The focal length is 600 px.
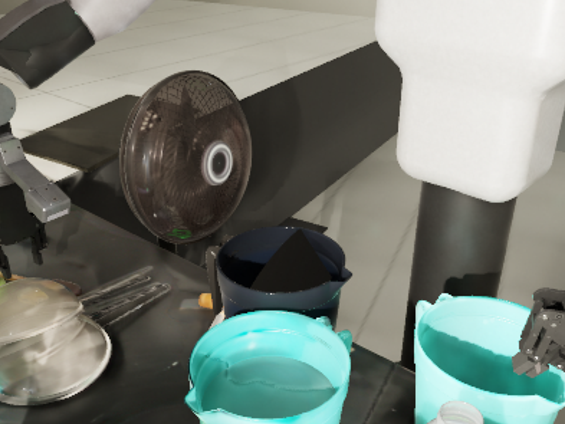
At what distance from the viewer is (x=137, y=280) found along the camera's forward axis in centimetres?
99.5

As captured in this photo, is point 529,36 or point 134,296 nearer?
point 529,36

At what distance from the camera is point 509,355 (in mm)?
667

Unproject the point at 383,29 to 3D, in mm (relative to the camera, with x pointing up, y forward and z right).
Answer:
(224, 731, 124)

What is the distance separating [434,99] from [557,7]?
7.06 inches

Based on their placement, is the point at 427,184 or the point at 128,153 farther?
the point at 128,153

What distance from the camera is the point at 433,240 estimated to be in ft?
2.716

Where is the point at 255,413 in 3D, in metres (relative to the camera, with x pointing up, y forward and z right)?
(-0.197, 0.582, -0.027)

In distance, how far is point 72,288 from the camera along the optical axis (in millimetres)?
960

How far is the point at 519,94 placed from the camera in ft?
2.178

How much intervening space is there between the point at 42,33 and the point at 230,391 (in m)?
0.536

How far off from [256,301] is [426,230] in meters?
0.303

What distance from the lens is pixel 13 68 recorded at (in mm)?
793

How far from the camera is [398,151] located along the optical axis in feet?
2.646

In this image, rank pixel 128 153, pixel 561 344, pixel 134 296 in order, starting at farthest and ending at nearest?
pixel 128 153, pixel 134 296, pixel 561 344

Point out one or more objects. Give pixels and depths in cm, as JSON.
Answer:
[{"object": "standing electric fan", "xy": [181, 170], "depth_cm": 104.9}, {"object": "teal pitcher", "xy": [245, 393], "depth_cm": 60.6}, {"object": "large strainer", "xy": [62, 352], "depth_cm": 77.7}]

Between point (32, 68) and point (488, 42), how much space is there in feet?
1.913

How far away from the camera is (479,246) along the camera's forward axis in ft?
2.636
